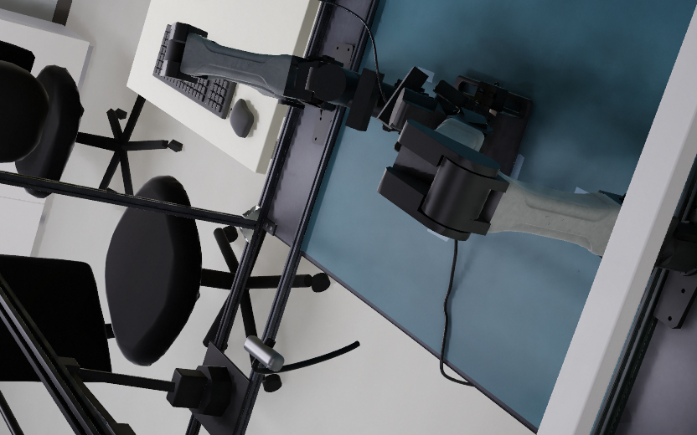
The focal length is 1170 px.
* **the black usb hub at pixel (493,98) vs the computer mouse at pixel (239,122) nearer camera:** black usb hub
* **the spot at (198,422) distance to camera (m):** 2.49
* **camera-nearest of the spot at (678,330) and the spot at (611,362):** spot at (611,362)
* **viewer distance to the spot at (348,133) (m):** 2.20
